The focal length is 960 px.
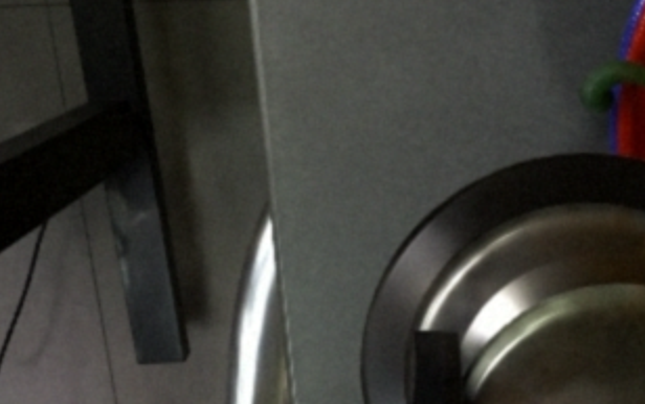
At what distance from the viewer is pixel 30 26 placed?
1183 mm

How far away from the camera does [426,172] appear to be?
0.279 m

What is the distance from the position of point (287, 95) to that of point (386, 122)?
0.095ft

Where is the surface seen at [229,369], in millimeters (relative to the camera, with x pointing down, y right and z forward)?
(69, -38, 399)

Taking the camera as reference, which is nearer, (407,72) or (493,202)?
(493,202)

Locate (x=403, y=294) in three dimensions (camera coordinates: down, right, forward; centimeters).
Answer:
(1.7, 1.5, 17.5)

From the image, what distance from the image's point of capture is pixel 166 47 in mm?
1164

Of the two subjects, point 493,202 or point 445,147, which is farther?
point 445,147

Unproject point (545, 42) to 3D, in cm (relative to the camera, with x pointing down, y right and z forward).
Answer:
(-4.4, 6.1, 26.4)

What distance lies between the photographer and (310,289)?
0.294 meters

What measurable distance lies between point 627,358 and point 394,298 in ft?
0.160

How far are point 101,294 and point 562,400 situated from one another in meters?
1.170

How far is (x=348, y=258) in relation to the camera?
290 millimetres

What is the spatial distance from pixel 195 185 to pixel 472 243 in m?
1.050

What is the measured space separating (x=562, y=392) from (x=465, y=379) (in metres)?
0.015

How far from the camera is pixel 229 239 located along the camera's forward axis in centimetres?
121.8

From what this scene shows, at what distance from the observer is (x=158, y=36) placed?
3.815 ft

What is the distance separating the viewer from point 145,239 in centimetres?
114.4

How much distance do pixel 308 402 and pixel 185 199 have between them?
924mm

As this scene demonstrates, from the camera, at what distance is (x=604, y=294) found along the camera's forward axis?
140mm
